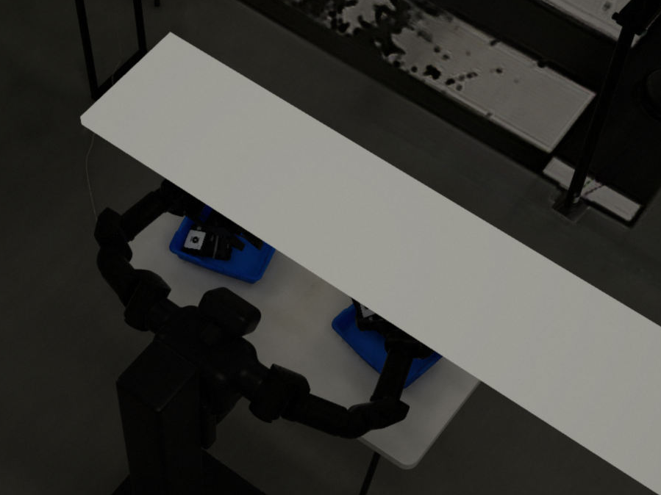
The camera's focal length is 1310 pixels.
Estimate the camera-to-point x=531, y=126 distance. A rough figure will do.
about 5.6 m
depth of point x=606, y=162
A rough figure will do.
about 5.5 m
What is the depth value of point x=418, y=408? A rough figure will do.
about 4.0 m
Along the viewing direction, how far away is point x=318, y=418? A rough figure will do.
about 3.5 m
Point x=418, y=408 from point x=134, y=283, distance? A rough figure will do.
about 1.0 m
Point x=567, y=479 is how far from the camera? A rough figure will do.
about 4.7 m
